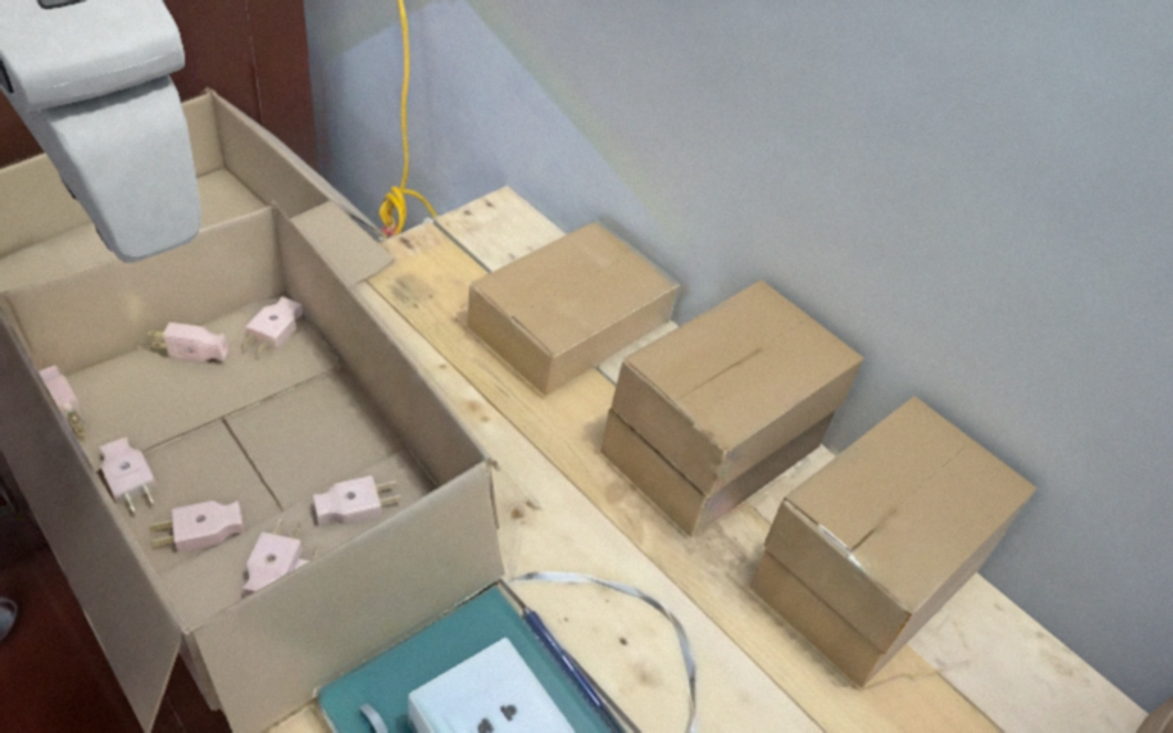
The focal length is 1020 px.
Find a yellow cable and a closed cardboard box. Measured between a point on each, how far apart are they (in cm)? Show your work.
Yellow cable: pixel (385, 214), depth ≈ 104.9 cm
Closed cardboard box: pixel (579, 326), depth ≈ 80.3 cm
Gap in the image plane ≈ 23.6 cm
Depth gap = 104.9 - 80.3 = 24.6 cm
Distance = √(gap in the image plane² + depth gap²) = √(23.6² + 24.6²) = 34.1 cm
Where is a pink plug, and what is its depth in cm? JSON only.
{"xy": [199, 533], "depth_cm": 67.3}
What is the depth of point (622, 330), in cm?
83.2
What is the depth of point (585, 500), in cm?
75.0
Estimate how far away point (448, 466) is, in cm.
70.3
